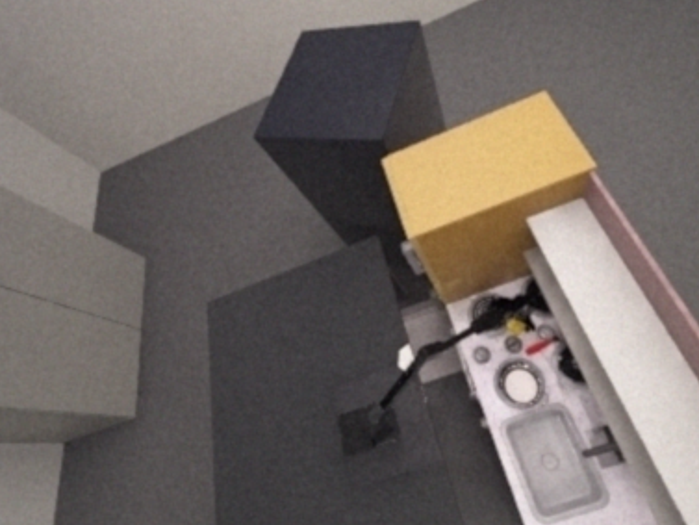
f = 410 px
I'd like the distance from the camera to point column 349, row 351.
A: 3.69 m
B: 1.87 m
C: 1.33 m
D: 2.63 m
C
Is point column 482, row 121 nearer to the camera than point column 685, row 141, or the other way round?
A: point column 685, row 141
B: point column 482, row 121
B
Guess how far the silver pot located at column 523, row 381 is from the lens.
A: 1.09 m
B: 3.79 m
C: 1.65 m
D: 2.50 m
A
Estimate the camera's range to point column 249, row 255.
A: 2.31 m
B: 3.54 m
A
Not the pixel distance, the real one: how far is point column 470, row 288 from the silver pot located at column 523, row 381?
A: 0.16 m
B: 0.29 m
B
How far off is point column 521, row 186 from whoever took this picture?
A: 0.81 m
B: 0.43 m
C: 0.23 m
A
